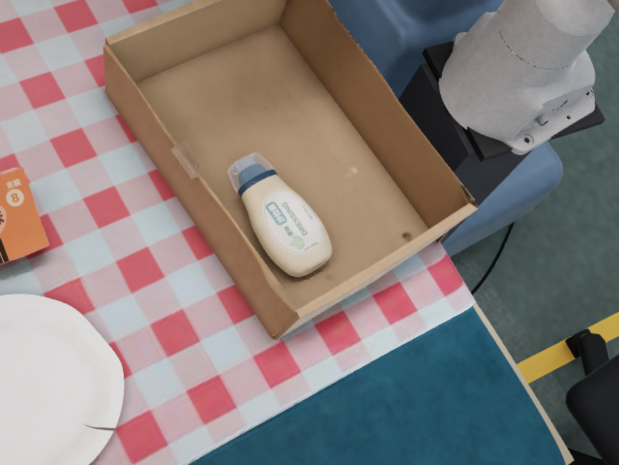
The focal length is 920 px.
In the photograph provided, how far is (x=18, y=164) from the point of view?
1006 millimetres

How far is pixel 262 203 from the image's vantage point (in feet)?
3.34

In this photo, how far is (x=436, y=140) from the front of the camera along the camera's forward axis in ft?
4.03

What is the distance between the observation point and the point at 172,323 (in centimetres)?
97.7

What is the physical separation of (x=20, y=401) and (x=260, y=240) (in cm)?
30.1

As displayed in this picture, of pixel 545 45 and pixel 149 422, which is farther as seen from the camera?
pixel 545 45

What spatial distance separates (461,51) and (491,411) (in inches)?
17.79

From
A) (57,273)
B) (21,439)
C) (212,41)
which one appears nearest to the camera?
(21,439)

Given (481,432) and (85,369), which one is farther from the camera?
(481,432)

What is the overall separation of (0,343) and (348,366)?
1.198 ft

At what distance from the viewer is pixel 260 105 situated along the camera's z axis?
1.11m

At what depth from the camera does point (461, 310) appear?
3.519ft

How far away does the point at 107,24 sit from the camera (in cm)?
110.9

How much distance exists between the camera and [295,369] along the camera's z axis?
0.99 metres

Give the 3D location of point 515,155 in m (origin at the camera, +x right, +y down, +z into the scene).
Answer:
(0.285, -0.106, 1.268)

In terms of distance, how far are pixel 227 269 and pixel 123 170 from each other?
165 millimetres

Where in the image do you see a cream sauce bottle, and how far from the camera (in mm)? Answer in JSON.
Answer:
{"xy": [306, 243], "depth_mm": 1009}

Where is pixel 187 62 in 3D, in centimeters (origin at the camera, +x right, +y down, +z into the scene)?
(-14.8, -20.6, 111.2)
